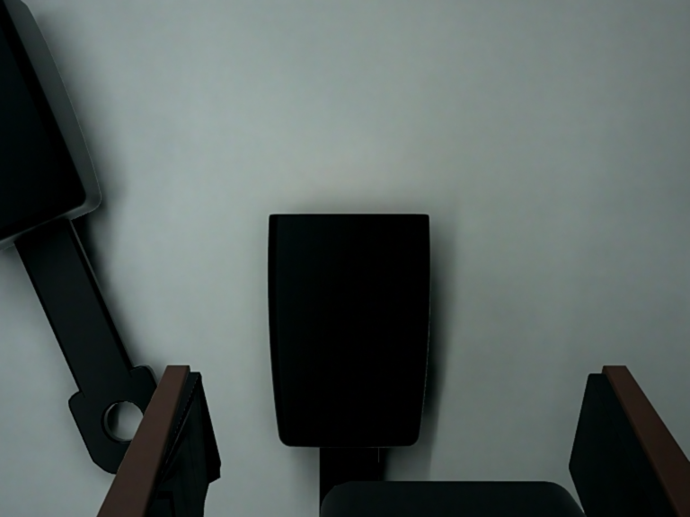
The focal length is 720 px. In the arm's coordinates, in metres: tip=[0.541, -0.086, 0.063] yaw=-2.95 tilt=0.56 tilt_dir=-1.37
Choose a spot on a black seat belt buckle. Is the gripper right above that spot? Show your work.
Black seat belt buckle: at (340, 319)
Where the gripper would land: (378, 372)
Error right in the image ≈ -0.011 m
Error up in the image ≈ 0.015 m
Image right, in the arm's axes = (cos(yaw), sin(yaw)) = (cos(-2.95), sin(-2.95)) = (-0.982, -0.190)
Image up, in the arm's axes = (-sin(yaw), cos(yaw)) = (0.190, -0.982)
Move = error right * image right + error up * image up = -0.011 * (-0.982, -0.190) + 0.015 * (0.190, -0.982) = (0.014, -0.013) m
New position = tip + move = (0.541, -0.086) + (0.014, -0.013) = (0.555, -0.099) m
Distance to move = sqrt(0.014^2 + (-0.013)^2) = 0.019 m
Lined up (within 0.02 m)? 0.019 < 0.02, so yes
